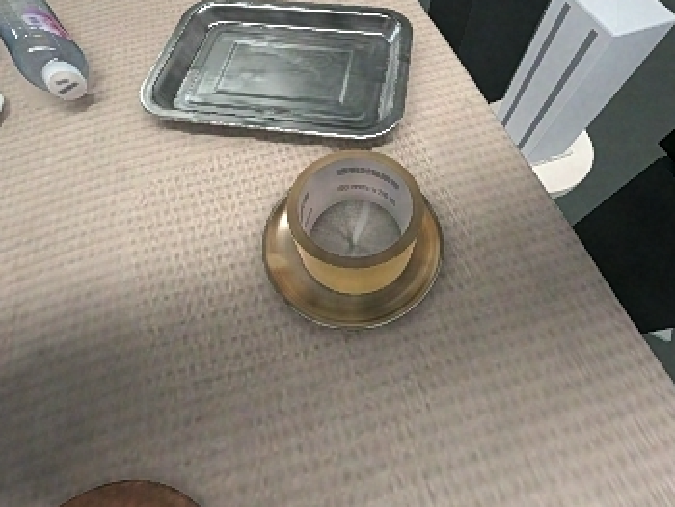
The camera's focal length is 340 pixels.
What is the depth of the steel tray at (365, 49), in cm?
35.7
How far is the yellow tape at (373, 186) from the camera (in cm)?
24.5
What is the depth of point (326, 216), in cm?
28.6
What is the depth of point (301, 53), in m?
0.376
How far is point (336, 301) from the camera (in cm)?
25.4
